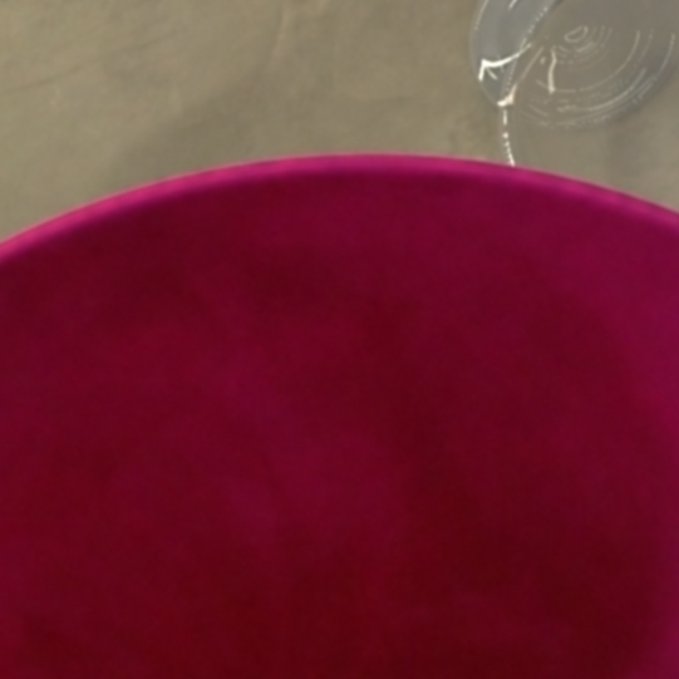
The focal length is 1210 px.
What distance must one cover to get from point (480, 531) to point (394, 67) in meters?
0.323

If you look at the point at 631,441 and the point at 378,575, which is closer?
the point at 631,441

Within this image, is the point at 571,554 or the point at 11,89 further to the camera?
the point at 11,89

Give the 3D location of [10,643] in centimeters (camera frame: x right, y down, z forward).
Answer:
(-3.3, 3.0, 12.0)

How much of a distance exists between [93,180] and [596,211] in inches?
16.29

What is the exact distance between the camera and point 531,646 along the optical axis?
13.2 cm

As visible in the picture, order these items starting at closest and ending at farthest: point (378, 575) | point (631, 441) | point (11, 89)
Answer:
1. point (631, 441)
2. point (378, 575)
3. point (11, 89)

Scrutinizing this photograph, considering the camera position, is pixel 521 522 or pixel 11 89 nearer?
pixel 521 522

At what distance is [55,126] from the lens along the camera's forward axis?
0.473 meters

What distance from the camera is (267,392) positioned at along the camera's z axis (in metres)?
0.106

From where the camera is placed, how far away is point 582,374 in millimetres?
88

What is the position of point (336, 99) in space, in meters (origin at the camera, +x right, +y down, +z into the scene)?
(-0.001, -0.086, 0.433)

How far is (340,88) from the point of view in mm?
433

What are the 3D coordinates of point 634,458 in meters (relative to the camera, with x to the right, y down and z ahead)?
(0.023, 0.009, 0.097)

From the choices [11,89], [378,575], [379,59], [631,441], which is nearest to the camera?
[631,441]

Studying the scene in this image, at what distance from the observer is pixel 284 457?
0.123 m

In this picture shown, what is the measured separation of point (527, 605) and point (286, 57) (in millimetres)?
342

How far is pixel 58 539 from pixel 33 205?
1.223ft

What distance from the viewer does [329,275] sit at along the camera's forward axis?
3.11 inches

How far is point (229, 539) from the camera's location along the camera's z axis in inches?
5.31

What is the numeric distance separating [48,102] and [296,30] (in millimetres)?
107

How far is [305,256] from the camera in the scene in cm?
7.6

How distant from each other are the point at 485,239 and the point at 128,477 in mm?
55
